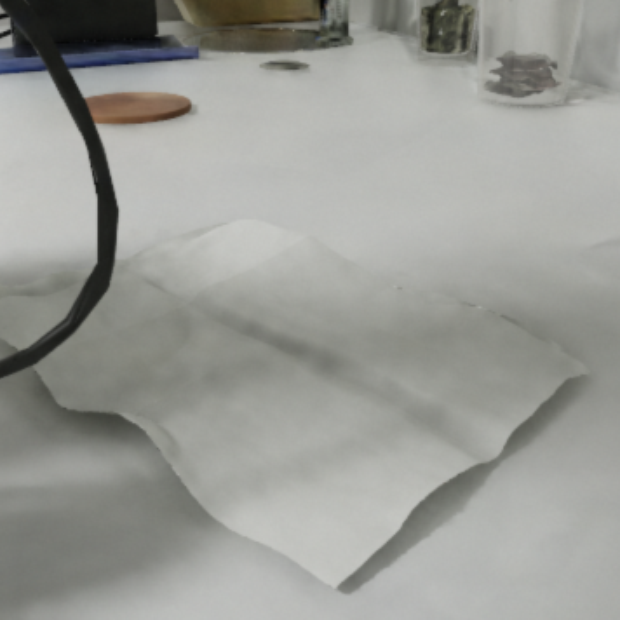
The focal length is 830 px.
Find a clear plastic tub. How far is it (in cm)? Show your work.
Position in the image: (523, 25)
Edges: (479, 26), (579, 26)
Size in the image = 579 - 479 = 100 px
Physical size ≈ 8.5 cm
Depth = focal length × physical size / size in the image = 830 × 8.5 / 100 = 70.5 cm
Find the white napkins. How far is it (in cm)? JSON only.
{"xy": [310, 410], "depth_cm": 27.6}
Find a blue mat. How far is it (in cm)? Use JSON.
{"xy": [173, 44], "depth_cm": 109.1}
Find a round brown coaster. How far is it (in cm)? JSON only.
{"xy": [171, 108], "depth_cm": 70.8}
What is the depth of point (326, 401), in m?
0.281
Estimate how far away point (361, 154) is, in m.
0.596
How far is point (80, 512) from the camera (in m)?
0.241
